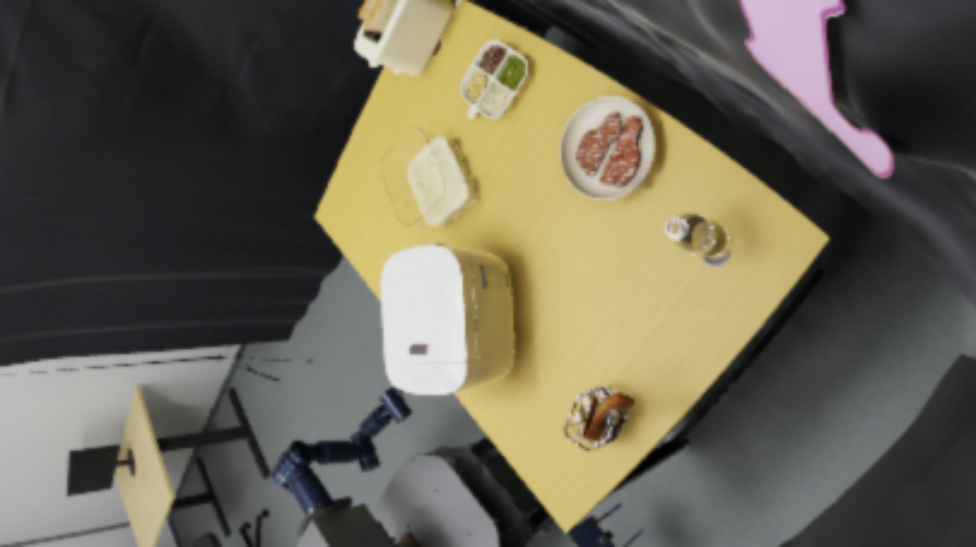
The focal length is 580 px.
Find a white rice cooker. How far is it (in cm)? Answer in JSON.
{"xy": [444, 328], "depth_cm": 113.0}
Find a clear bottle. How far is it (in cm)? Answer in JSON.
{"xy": [683, 234], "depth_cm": 75.9}
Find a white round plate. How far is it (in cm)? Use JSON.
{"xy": [598, 107], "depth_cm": 104.1}
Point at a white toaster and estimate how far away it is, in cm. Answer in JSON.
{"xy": [420, 22], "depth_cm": 125.9}
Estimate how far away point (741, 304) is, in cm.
89.3
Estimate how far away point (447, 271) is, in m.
1.118
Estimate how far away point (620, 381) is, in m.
1.073
